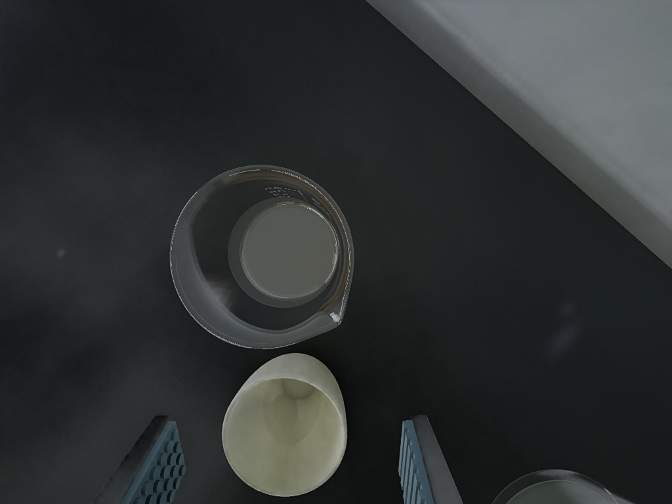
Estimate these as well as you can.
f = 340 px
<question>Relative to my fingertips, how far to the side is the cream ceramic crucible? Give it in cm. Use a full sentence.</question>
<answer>Lining my fingers up with the cream ceramic crucible takes a sideways move of 0.5 centimetres left.</answer>
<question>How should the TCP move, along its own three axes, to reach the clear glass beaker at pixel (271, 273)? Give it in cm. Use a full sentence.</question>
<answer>From the current fingertip position, the clear glass beaker at pixel (271, 273) is reached by moving 1.1 centimetres left, 4.4 centimetres up and 3.3 centimetres forward.</answer>
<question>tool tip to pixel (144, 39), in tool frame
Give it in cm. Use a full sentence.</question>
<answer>In the end effector's own frame, reaching pixel (144, 39) takes a move of 7.2 centimetres left, 13.5 centimetres up and 8.6 centimetres forward.</answer>
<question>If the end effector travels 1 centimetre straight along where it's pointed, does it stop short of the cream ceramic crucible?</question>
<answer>yes</answer>
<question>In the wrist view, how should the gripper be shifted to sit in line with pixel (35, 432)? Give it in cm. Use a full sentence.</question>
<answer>To point right at pixel (35, 432), I need to shift 12.8 centimetres left and 3.7 centimetres down.</answer>
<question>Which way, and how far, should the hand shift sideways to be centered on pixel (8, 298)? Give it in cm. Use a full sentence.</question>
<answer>The arm's lateral step to align the jaws with pixel (8, 298) is 13.8 centimetres left.</answer>
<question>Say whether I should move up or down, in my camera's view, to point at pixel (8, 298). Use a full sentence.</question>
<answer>Aiming the end effector at pixel (8, 298) requires, in the camera image, a move up.</answer>
